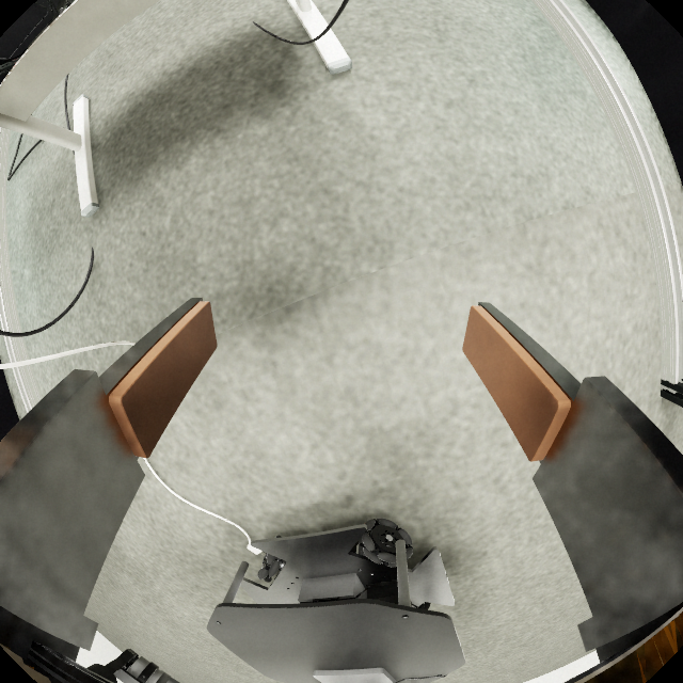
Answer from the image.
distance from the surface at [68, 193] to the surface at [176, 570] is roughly 1.322 m
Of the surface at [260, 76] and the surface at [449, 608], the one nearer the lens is the surface at [260, 76].
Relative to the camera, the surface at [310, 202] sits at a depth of 0.577 m.
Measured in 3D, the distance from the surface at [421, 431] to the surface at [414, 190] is 0.495 m.
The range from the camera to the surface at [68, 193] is 0.616 m.
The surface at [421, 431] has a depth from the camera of 0.642 m.
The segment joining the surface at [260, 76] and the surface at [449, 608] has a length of 1.633 m.
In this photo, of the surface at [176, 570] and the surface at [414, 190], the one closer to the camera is the surface at [414, 190].
